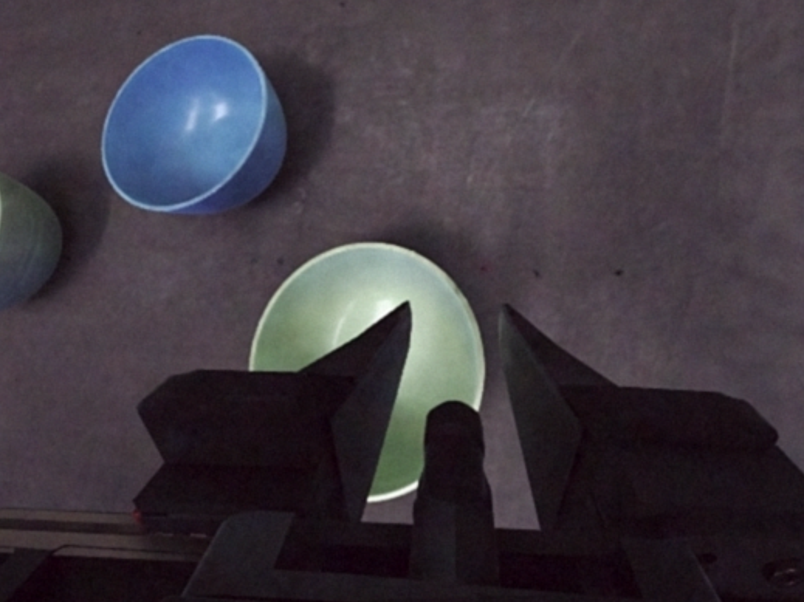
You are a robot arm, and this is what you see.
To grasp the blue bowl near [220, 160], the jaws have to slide left.
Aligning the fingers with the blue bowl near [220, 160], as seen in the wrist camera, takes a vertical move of 3.7 centimeters up.
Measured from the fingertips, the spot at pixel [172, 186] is 27.4 centimeters away.
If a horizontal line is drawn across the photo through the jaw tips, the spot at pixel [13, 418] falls below it.
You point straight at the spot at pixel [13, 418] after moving 37.2 centimeters to the left and 15.9 centimeters down.
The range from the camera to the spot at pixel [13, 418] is 28.0 centimeters.
